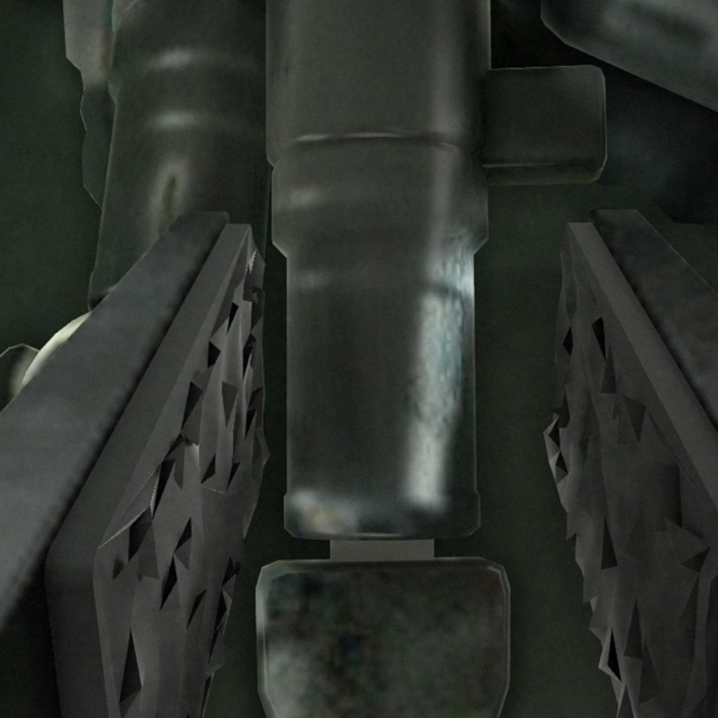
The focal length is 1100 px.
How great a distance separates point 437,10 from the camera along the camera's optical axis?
96 mm

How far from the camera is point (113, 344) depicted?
6.4 cm

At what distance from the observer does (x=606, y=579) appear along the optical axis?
72mm

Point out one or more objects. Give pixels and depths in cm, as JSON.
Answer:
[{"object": "ignition switch", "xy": [386, 154], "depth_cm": 9.4}]

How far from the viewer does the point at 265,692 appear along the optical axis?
9.6cm

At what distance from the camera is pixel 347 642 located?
97mm

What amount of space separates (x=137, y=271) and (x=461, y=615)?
44mm

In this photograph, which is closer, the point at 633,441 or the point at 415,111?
the point at 633,441

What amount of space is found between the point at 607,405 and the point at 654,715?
2.0cm

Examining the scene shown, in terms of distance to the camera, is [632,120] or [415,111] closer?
[415,111]

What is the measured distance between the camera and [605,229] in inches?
3.35

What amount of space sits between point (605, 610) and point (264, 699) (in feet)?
0.12

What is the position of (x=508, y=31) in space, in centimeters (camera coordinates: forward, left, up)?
(12.5, -1.7, 3.7)

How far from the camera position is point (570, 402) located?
87 millimetres

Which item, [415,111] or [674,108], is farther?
[674,108]

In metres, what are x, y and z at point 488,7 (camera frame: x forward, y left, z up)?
(0.103, -0.012, 0.033)

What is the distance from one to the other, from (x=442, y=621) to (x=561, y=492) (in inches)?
0.70

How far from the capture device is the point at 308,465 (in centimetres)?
9.6
